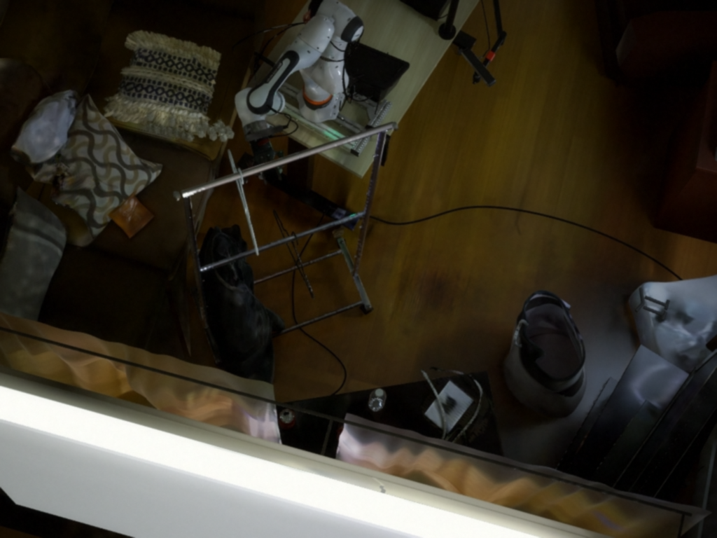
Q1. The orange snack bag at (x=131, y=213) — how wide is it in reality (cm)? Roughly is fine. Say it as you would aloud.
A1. Thirteen centimetres

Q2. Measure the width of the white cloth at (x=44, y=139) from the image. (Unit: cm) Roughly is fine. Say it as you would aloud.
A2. Eighteen centimetres

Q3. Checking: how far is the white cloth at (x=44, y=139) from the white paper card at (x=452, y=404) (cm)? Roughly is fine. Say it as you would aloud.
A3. One hundred ninety-seven centimetres

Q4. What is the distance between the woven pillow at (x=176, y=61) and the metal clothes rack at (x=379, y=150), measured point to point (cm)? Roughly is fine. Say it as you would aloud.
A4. One hundred forty-three centimetres

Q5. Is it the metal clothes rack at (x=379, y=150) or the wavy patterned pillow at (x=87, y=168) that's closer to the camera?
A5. The metal clothes rack

